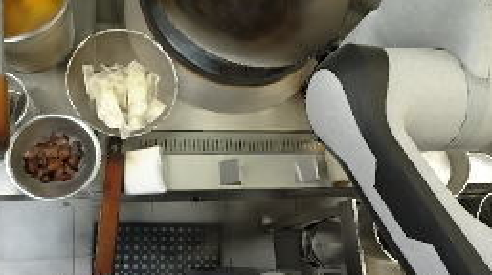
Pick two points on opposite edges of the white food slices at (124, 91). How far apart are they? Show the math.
True size ≈ 15.8 cm
Endpoints: (119, 64), (132, 131)
Apparent size = √((132 - 119)² + (131 - 64)²) = 68 px
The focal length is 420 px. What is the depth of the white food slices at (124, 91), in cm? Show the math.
Distance = focal length · true size / apparent size = 420 · 15.8 / 68 = 97.6 cm
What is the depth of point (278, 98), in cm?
105.7
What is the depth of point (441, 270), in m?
0.277
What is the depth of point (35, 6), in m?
0.849
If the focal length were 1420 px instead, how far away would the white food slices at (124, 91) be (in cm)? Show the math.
Distance = focal length · true size / apparent size = 1420 · 15.8 / 68 = 329.9 cm
